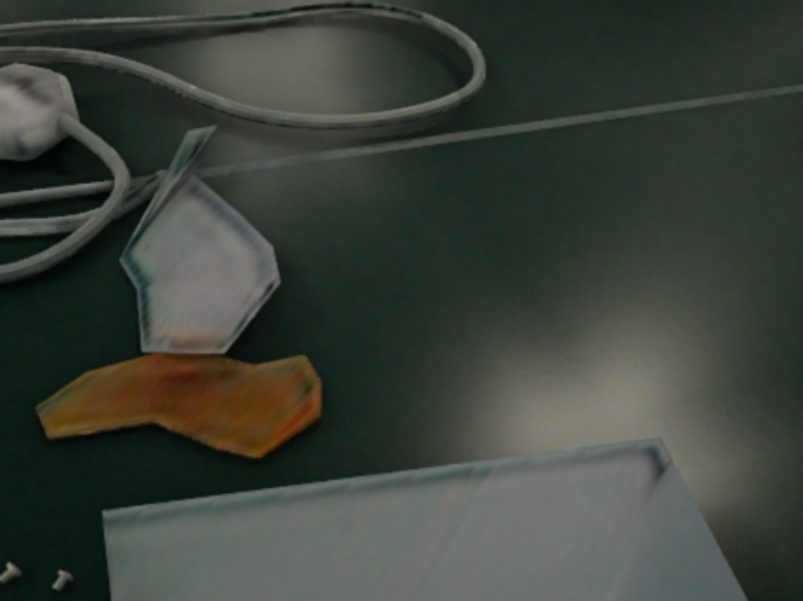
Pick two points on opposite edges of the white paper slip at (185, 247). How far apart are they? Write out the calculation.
True size ≈ 4.9 cm
Edge pixels: (121, 263), (254, 230)
Size in pixels = sqrt((254 - 121)^2 + (263 - 230)^2) = 137 px
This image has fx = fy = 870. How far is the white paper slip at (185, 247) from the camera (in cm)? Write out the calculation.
Distance from the camera = focal length * true size / size in pixels = 870 * 4.9 / 137 = 31.1 cm
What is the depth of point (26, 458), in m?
0.25
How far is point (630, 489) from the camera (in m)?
0.23
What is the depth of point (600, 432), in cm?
29.3
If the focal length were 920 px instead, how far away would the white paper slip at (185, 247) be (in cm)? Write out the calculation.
Distance from the camera = focal length * true size / size in pixels = 920 * 4.9 / 137 = 32.9 cm
